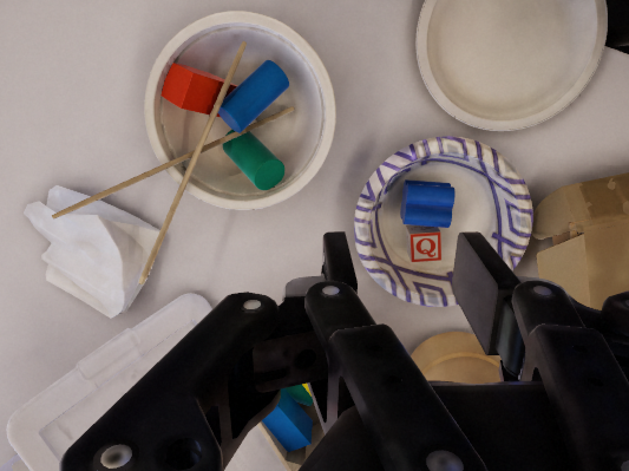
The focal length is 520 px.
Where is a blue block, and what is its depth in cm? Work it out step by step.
Position in the image: (428, 207)
Endpoints: (402, 201), (453, 205)
Size in pixels = sqrt((453 - 402)^2 + (205 - 201)^2) = 51 px
Real size: about 4.2 cm
Distance from the camera = focal length * real size / size in pixels = 520 * 4.2 / 51 = 42.8 cm
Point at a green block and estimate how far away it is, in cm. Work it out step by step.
Position in the image: (272, 172)
Endpoints: (235, 138), (277, 184)
Size in pixels = sqrt((277 - 235)^2 + (184 - 138)^2) = 62 px
Real size: about 5.4 cm
Distance from the camera = focal length * real size / size in pixels = 520 * 5.4 / 62 = 45.3 cm
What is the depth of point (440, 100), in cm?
44.4
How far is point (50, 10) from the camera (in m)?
0.467
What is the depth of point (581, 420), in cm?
7.8
